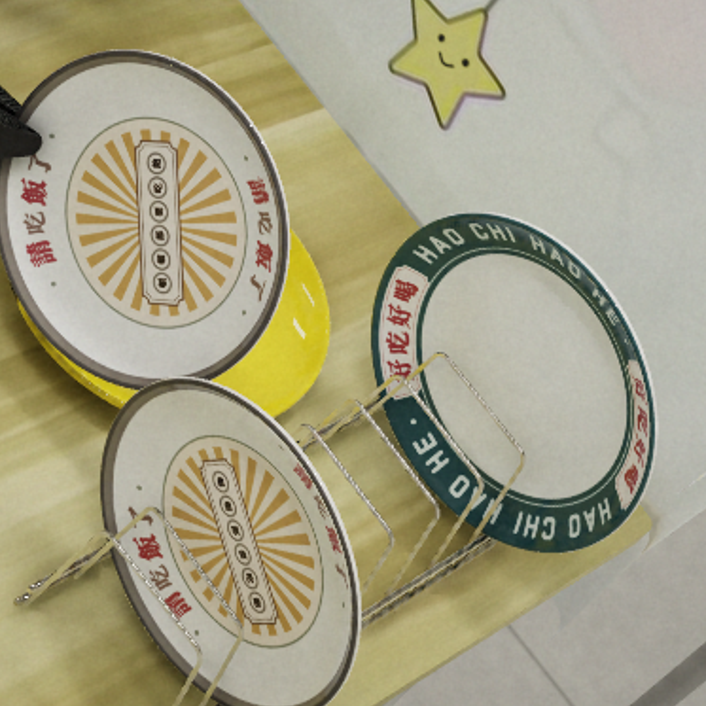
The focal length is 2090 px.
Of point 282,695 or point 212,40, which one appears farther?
point 212,40

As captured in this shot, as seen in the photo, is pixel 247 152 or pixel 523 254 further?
pixel 523 254

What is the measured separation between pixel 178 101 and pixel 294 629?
0.272 metres

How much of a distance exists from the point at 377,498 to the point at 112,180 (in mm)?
254

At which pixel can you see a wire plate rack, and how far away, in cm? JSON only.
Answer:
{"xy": [324, 434], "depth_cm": 119.7}

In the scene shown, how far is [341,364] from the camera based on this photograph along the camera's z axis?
4.142 feet

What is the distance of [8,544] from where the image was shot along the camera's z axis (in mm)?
1088

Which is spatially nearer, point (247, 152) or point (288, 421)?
point (247, 152)

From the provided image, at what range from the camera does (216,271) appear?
3.540 ft

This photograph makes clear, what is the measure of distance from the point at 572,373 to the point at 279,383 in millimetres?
178

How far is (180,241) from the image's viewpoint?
1.085 meters

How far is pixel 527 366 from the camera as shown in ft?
3.815

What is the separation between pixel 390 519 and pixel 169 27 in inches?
14.71

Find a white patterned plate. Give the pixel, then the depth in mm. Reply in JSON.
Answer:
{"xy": [201, 211], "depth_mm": 1075}

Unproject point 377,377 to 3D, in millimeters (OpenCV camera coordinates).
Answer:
(14, 14, 1224)

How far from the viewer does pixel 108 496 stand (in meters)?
1.076

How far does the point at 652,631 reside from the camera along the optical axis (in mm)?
2269

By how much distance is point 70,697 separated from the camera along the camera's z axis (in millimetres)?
1053

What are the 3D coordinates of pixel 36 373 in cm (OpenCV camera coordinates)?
(-17.5, 1.1, 115.8)
